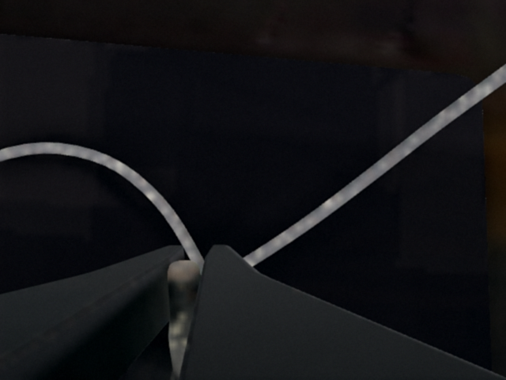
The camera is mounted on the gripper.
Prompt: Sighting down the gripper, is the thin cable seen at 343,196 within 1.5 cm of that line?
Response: No

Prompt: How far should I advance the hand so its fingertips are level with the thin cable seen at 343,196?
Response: 5 cm

